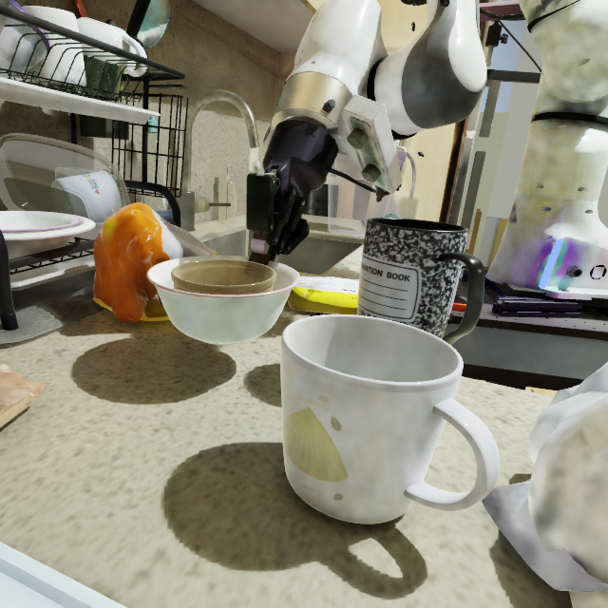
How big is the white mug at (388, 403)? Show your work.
Physical span: about 12.9 cm
Edges: (386, 320), (393, 519)
Span in pixels = sqrt((393 - 386)^2 + (519 - 320)^2) = 199 px
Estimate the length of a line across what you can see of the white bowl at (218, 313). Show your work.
Physical span: about 11.4 cm
Edges: (161, 300), (286, 300)
Span in pixels = 286 - 161 = 125 px
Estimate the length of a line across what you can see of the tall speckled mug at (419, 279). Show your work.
Physical span: about 10.5 cm
Edges: (360, 271), (484, 289)
Span in pixels = sqrt((484 - 360)^2 + (289 - 271)^2) = 125 px
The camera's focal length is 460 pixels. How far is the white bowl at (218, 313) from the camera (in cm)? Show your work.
Depth = focal length * physical span / span in pixels = 460 * 11.4 / 125 = 42.0 cm
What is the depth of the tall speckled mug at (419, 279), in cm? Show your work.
Depth = focal length * physical span / span in pixels = 460 * 10.5 / 125 = 38.6 cm
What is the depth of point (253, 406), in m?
0.40
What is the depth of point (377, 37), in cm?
54.1
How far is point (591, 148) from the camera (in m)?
0.66
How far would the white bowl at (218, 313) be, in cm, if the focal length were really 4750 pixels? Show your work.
Depth = focal length * physical span / span in pixels = 4750 * 11.4 / 125 = 433.2 cm
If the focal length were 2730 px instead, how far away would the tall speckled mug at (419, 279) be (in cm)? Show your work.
Depth = focal length * physical span / span in pixels = 2730 * 10.5 / 125 = 229.3 cm
